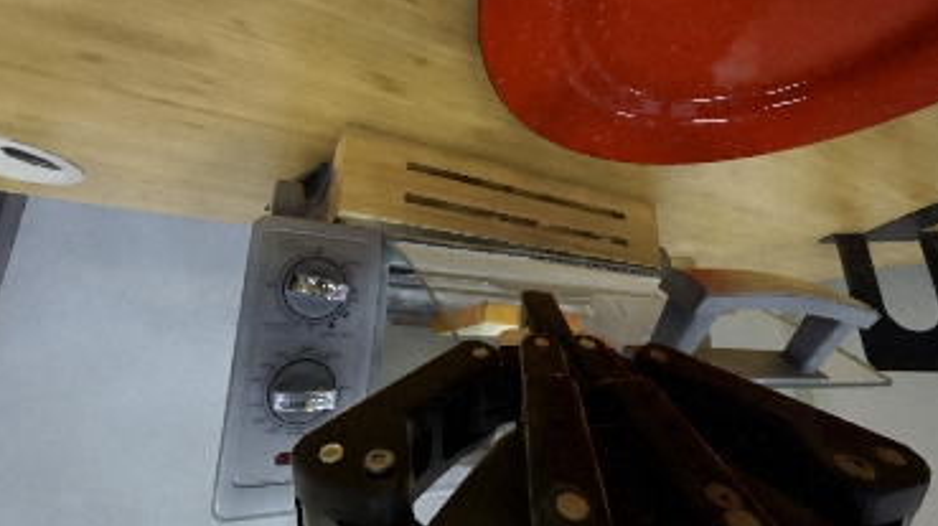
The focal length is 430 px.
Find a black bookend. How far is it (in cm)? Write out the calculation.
Pixel: (893, 344)
Opposite edges: (908, 213), (908, 370)
Size in pixels = 370 - 213 = 157 px
Physical size: about 16.4 cm
Depth = focal length * physical size / size in pixels = 430 * 16.4 / 157 = 44.9 cm
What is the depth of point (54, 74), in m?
0.253
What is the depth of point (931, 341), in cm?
45.8
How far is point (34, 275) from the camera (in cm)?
57.0
